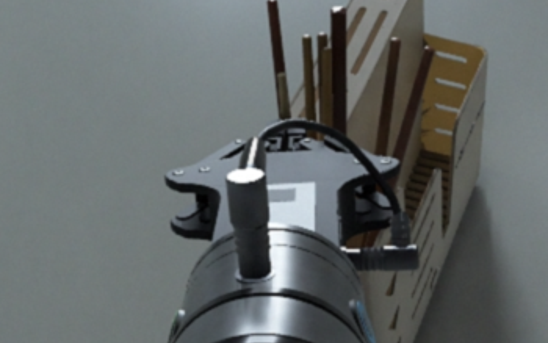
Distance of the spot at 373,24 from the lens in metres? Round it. 0.55
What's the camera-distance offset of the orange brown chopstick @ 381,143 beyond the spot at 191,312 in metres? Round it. 0.18
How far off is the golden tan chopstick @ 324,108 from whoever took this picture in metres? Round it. 0.45
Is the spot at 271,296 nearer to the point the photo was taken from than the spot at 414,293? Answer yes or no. Yes
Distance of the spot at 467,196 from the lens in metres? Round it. 0.65
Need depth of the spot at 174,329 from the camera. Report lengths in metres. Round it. 0.28
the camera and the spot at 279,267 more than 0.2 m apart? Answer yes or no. Yes
